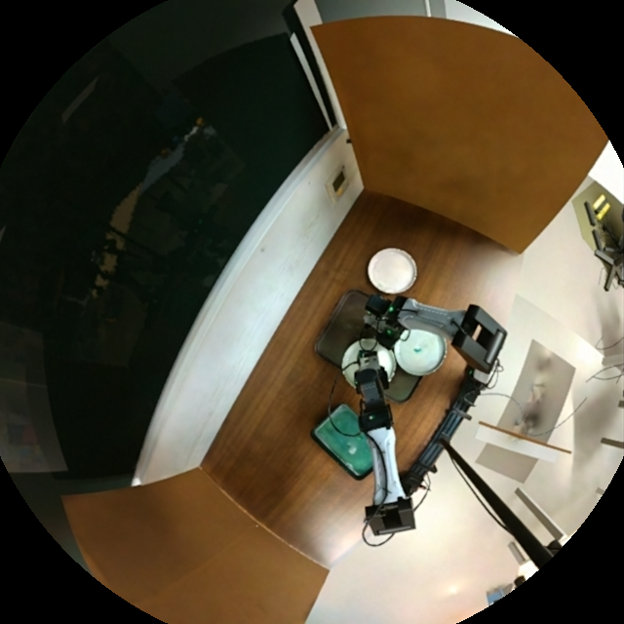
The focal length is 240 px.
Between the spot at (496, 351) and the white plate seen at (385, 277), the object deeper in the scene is the white plate seen at (385, 277).
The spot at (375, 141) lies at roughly 67.7 cm from the camera.
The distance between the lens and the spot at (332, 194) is 80.6 cm.
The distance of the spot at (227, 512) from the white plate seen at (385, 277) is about 122.2 cm.
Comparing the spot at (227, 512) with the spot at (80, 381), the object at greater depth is the spot at (227, 512).
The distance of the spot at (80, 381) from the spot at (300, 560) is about 107.4 cm.
